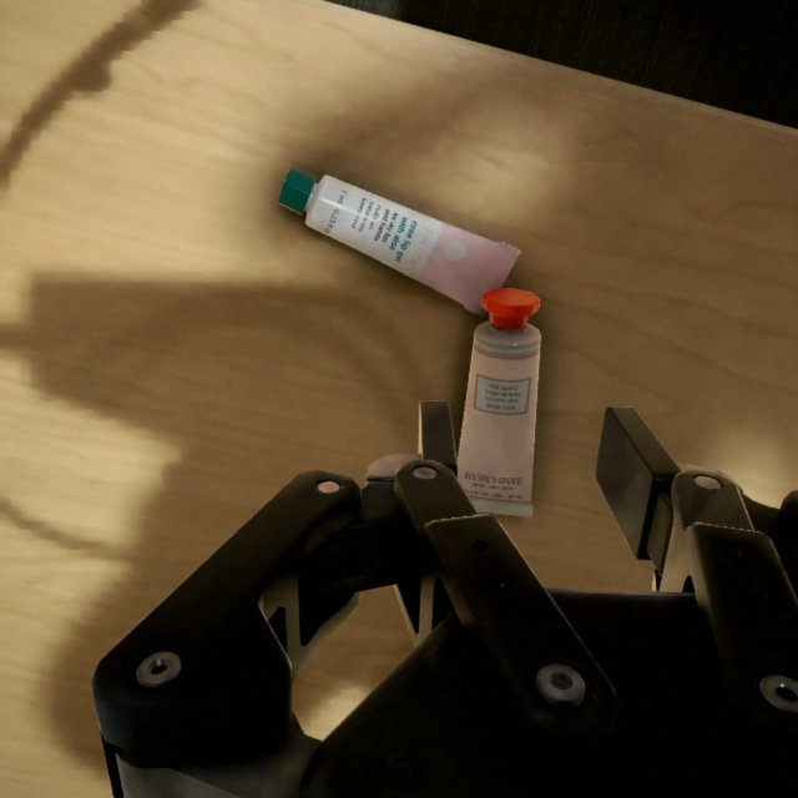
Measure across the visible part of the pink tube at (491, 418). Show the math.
Real size: about 2.3 cm
Edges: (464, 417), (535, 420)
Size in pixels = sqrt((535 - 464)^2 + (420 - 417)^2) = 71 px
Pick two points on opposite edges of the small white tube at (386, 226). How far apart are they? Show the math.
Real size: about 7.2 cm
Edges: (286, 176), (502, 284)
Size in pixels = sqrt((502 - 286)^2 + (284 - 176)^2) = 241 px
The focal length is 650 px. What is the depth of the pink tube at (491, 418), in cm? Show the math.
Depth = focal length * real size / size in pixels = 650 * 2.3 / 71 = 21.1 cm
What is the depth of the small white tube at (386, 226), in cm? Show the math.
Depth = focal length * real size / size in pixels = 650 * 7.2 / 241 = 19.4 cm
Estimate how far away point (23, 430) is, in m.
0.226
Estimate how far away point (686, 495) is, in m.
0.120
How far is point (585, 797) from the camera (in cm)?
6.8
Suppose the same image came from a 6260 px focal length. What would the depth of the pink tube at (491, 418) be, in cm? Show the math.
Depth = focal length * real size / size in pixels = 6260 * 2.3 / 71 = 202.8 cm
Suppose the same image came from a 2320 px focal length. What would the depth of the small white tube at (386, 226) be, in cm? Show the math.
Depth = focal length * real size / size in pixels = 2320 * 7.2 / 241 = 69.3 cm
